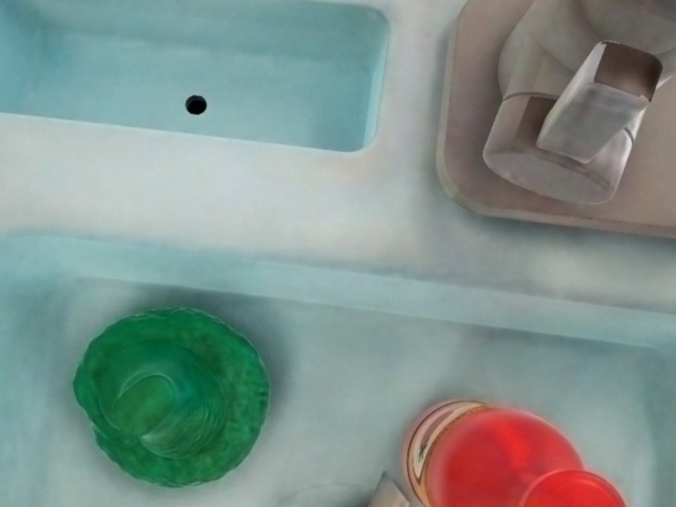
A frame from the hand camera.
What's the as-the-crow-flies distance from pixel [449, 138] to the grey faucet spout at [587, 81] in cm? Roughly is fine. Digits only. 7
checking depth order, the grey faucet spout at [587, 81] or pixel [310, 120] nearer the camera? grey faucet spout at [587, 81]
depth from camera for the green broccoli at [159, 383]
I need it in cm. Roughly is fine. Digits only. 20
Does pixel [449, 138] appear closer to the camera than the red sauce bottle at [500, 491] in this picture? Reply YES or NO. NO.
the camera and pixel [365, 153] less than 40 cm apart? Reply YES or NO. YES.
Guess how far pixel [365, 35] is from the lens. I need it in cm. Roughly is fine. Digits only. 22
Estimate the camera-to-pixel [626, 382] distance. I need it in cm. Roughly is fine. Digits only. 25
